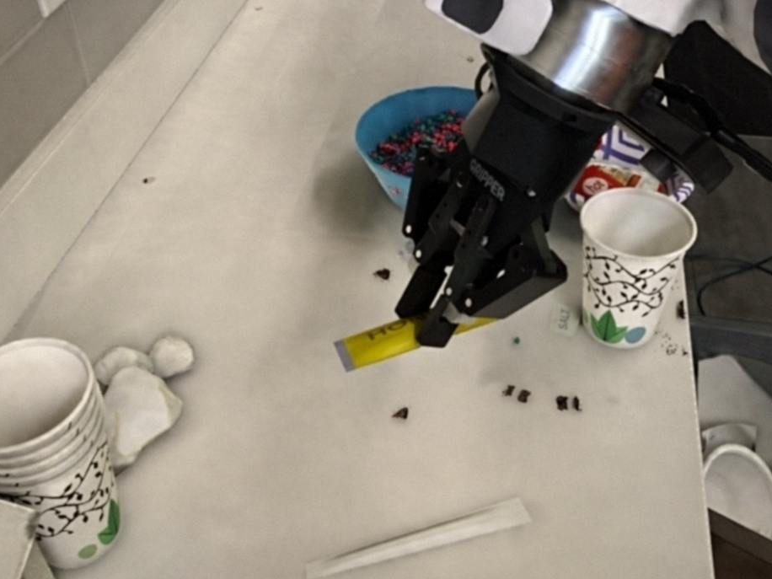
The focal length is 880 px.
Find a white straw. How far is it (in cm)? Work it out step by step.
Pixel: (503, 511)
Edges: (306, 567), (525, 509)
Apparent span = sqrt((525 - 306)^2 + (567 - 509)^2) = 227 px
True span ≈ 15.9 cm
Distance from the camera = focal length * true span / apparent span = 880 * 15.9 / 227 = 61.6 cm
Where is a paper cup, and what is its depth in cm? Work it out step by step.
Pixel: (626, 286)
Edges: (638, 188), (638, 346)
Apparent span = 346 - 188 = 158 px
True span ≈ 13.2 cm
Distance from the camera = focal length * true span / apparent span = 880 * 13.2 / 158 = 73.5 cm
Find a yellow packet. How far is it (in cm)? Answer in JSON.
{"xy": [391, 345], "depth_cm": 54.1}
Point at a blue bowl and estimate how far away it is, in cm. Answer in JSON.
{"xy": [455, 98], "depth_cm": 95.7}
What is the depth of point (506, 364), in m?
0.73
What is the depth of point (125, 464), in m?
0.66
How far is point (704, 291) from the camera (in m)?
2.00
